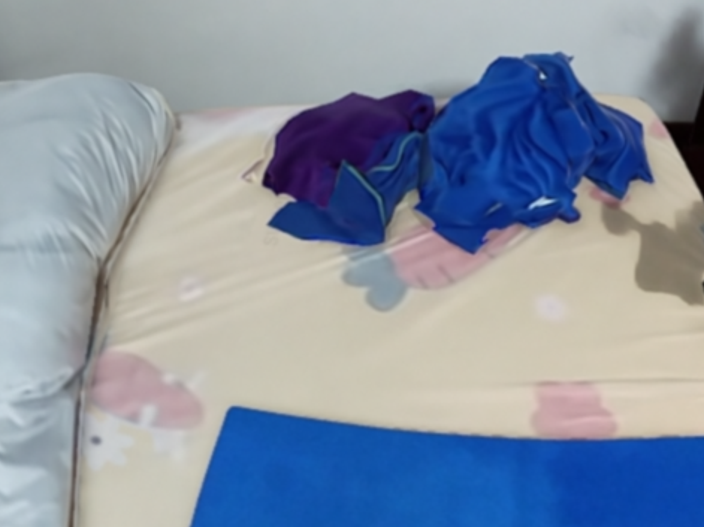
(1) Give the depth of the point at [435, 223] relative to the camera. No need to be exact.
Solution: about 79 cm
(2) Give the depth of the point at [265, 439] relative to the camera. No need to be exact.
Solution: about 60 cm
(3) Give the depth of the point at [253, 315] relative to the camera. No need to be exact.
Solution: about 72 cm
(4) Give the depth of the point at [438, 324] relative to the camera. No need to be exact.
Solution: about 67 cm
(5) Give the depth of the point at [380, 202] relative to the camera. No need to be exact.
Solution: about 76 cm
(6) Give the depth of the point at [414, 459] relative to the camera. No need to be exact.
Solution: about 55 cm
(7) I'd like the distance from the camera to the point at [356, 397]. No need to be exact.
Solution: about 62 cm
